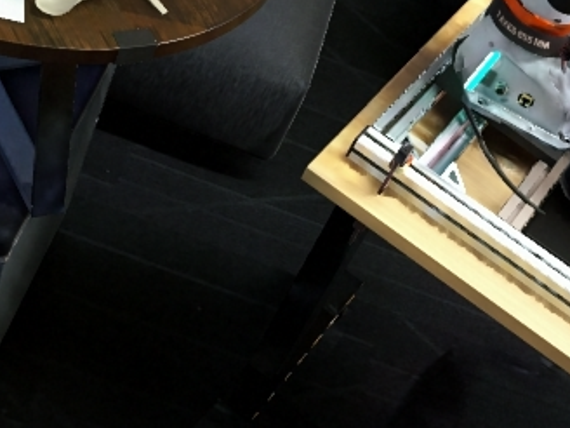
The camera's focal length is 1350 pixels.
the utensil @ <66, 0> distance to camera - 158 cm
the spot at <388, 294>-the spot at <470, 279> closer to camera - the spot at <470, 279>
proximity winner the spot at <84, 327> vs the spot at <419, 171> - the spot at <419, 171>
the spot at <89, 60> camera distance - 156 cm
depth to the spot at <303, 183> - 302 cm
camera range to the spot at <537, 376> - 289 cm
